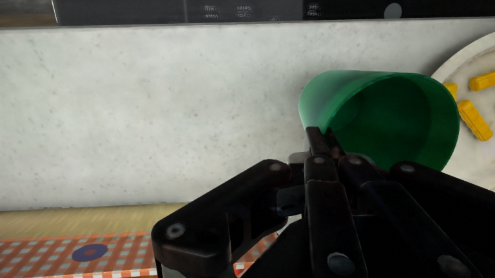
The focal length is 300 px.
Query: What's the forward offset of the toy fry at x=474, y=125 from the fingertips along the tool axis? In mm, please. Number only.
Result: 117
Query: am i left of the toy fry at x=474, y=125
True or false?
Result: true
